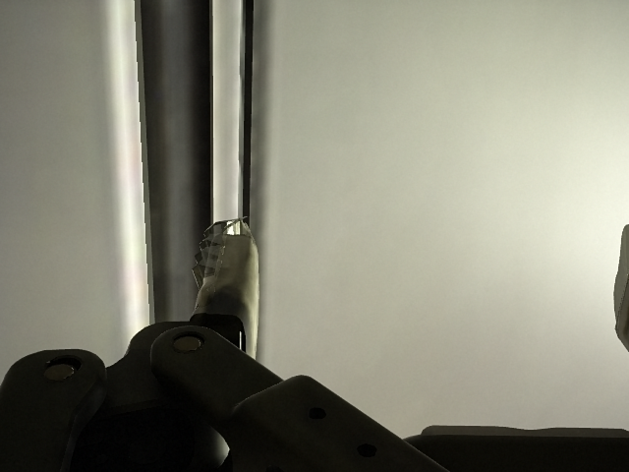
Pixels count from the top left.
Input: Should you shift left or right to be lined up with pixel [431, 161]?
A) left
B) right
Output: B
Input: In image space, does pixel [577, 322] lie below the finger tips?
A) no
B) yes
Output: B
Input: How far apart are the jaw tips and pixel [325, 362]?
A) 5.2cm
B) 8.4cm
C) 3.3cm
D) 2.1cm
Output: B
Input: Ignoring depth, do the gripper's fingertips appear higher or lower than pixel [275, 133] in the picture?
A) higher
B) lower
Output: B
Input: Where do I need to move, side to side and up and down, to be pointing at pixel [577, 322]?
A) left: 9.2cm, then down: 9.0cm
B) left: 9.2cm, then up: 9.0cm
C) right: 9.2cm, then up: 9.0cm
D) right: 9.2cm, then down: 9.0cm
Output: D
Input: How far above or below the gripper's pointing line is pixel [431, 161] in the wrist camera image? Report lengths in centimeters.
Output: Up: 0.2cm.
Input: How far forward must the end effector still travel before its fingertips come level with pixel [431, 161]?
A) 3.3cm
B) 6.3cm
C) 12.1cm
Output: B
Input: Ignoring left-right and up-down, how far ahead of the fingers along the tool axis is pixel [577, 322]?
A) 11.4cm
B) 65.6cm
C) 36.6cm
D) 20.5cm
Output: A
